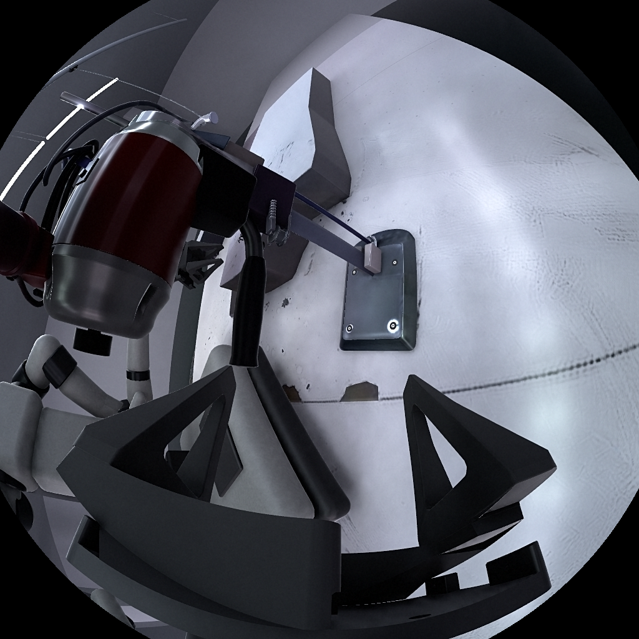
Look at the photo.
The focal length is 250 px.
Between the large grey angular slab seen at column 296, row 148 and the black power cord seen at column 151, row 105, the one lying at greater depth is the large grey angular slab.
Of the point at column 467, row 402 and the point at column 414, row 321, the one farther from the camera is the point at column 414, row 321.
From the lens, the point at column 68, row 416 is about 0.291 meters away.
The camera is separated from the point at column 397, row 375 by 0.416 meters.
The scene depth at the point at column 279, row 334 is 0.709 meters.
The distance between the camera and the point at column 472, row 92 comes out to 0.358 meters.
The depth of the point at column 402, row 428 is 0.383 meters.
